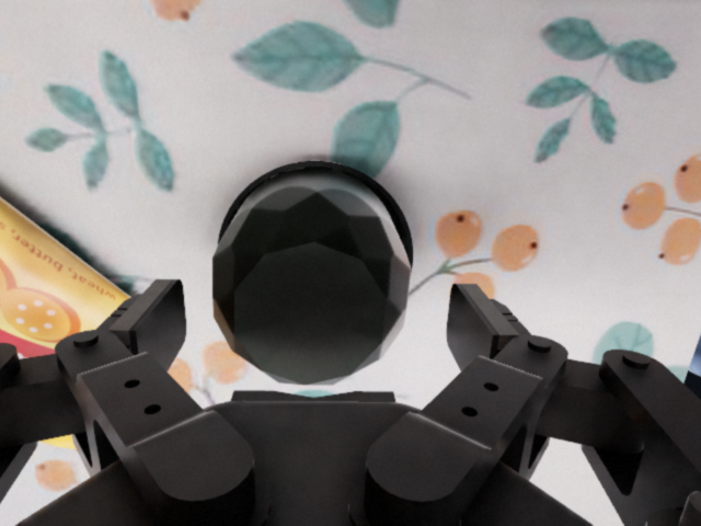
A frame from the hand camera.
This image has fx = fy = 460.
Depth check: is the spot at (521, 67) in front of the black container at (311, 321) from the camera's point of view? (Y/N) N
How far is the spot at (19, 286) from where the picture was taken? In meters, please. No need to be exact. It's roughly 0.18 m from the lens.
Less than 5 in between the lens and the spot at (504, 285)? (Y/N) N
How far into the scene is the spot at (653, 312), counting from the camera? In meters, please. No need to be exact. I'd say 0.23 m.
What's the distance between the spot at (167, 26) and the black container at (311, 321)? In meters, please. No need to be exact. That's roughly 0.13 m.
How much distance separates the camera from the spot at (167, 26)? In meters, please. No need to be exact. 0.18 m from the camera.
